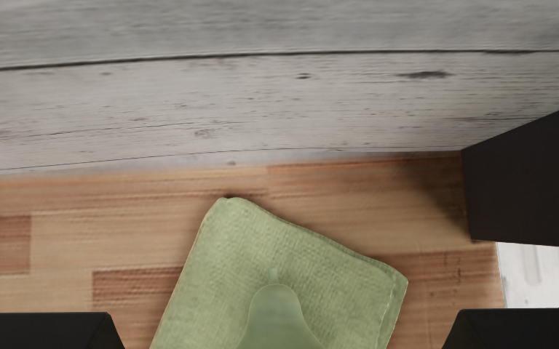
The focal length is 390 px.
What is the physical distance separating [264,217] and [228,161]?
0.117 feet

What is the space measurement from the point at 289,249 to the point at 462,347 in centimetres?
13.7

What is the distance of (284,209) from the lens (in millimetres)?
197

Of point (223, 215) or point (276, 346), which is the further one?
point (223, 215)

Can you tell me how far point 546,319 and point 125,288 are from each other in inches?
7.24

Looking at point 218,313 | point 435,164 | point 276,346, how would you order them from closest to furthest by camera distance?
1. point 276,346
2. point 218,313
3. point 435,164

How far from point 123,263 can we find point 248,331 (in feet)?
0.26

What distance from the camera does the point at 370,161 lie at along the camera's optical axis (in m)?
0.20

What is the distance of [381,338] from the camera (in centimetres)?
18.3

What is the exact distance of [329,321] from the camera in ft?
0.59

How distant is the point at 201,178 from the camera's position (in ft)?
0.65

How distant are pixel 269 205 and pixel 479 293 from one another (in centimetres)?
11.3

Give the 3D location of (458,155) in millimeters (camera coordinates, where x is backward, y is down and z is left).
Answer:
(-201, -10, -93)

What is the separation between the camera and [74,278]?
191 mm

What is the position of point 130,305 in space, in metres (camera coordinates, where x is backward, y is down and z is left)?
(-0.190, 0.064, 0.073)

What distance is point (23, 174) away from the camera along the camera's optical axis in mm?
198

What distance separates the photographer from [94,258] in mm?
193

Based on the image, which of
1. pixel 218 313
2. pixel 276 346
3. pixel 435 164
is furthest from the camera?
pixel 435 164

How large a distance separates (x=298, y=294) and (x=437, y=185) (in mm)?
90

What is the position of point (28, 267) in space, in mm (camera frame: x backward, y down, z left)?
(-192, 46, 124)

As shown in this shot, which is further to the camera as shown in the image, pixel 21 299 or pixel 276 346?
pixel 21 299

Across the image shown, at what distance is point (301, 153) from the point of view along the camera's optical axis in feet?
0.66

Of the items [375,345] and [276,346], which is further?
[375,345]
